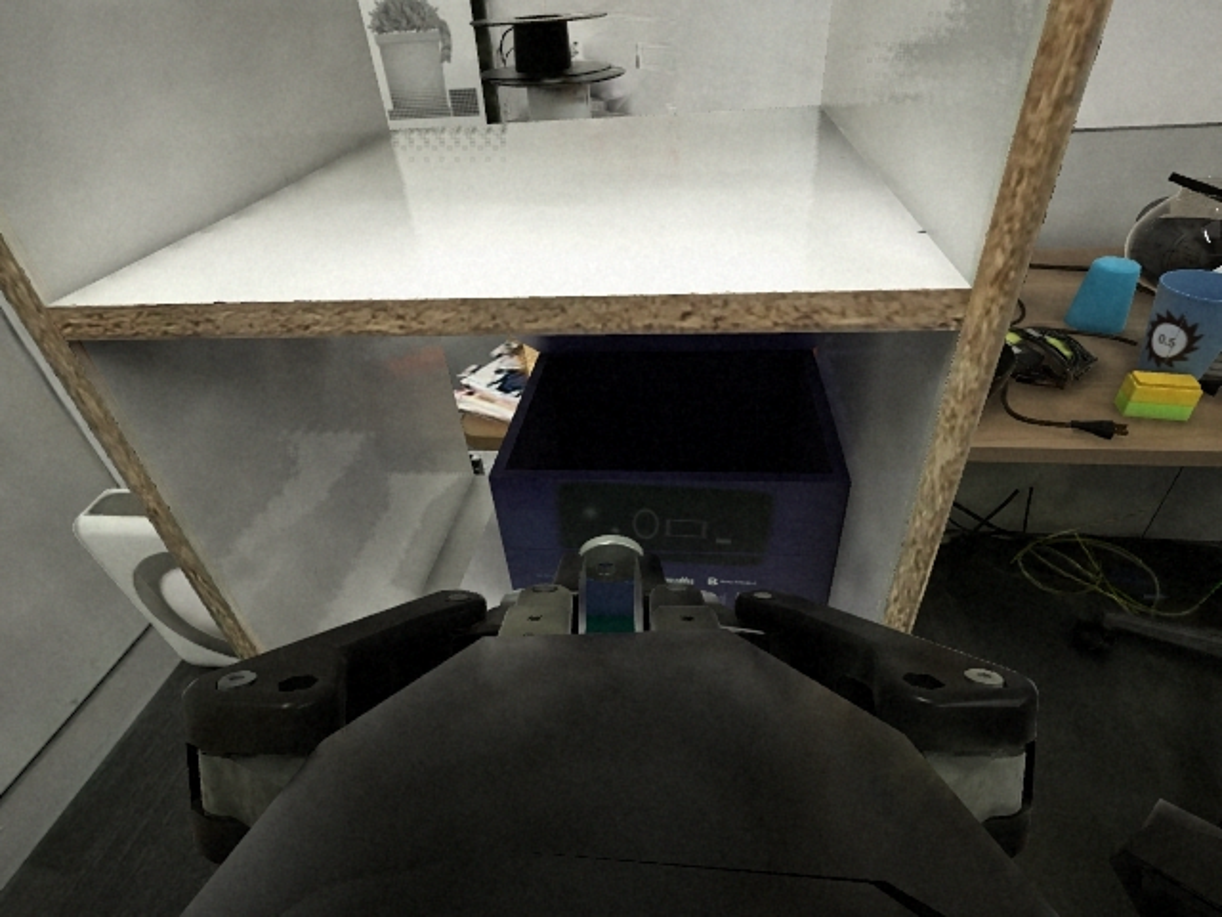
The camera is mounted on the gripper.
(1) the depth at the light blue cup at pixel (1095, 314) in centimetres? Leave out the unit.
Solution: 92.0
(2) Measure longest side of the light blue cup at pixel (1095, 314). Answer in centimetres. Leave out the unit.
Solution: 10.6
